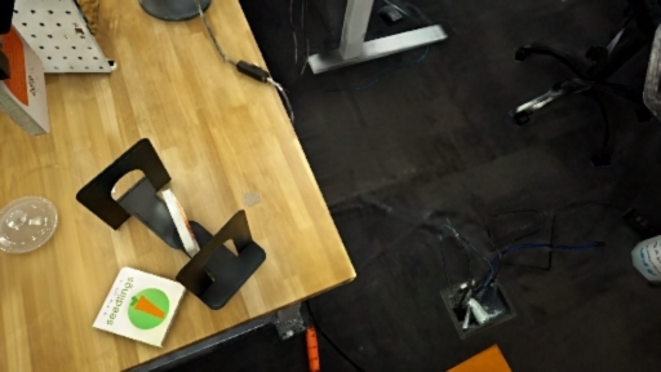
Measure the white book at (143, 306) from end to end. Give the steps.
True span ~ 10.2 cm
Opposite edges: (108, 295), (174, 317)
Span in pixels = sqrt((174 - 108)**2 + (317 - 295)**2) = 70 px
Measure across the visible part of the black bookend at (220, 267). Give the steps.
True span ~ 12.9 cm
Opposite edges: (199, 223), (234, 294)
Span in pixels = sqrt((234 - 199)**2 + (294 - 223)**2) = 79 px
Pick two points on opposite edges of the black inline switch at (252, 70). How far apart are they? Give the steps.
True span ~ 6.7 cm
Opposite edges: (236, 63), (267, 77)
Span in pixels = sqrt((267 - 236)**2 + (77 - 63)**2) = 34 px
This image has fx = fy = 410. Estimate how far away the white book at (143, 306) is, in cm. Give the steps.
Distance = focal length * true span / span in pixels = 410 * 10.2 / 70 = 59.7 cm
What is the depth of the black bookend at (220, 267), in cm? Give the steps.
Distance = focal length * true span / span in pixels = 410 * 12.9 / 79 = 66.9 cm
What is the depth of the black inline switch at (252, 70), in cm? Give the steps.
Distance = focal length * true span / span in pixels = 410 * 6.7 / 34 = 80.8 cm
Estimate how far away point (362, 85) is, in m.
1.737
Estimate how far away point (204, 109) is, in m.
0.754
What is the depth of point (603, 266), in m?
1.514
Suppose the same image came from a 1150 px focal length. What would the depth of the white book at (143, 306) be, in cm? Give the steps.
Distance = focal length * true span / span in pixels = 1150 * 10.2 / 70 = 167.6 cm
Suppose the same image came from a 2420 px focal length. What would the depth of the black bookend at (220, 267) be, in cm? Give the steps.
Distance = focal length * true span / span in pixels = 2420 * 12.9 / 79 = 395.2 cm
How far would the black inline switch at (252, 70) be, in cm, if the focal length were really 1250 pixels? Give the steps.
Distance = focal length * true span / span in pixels = 1250 * 6.7 / 34 = 246.3 cm
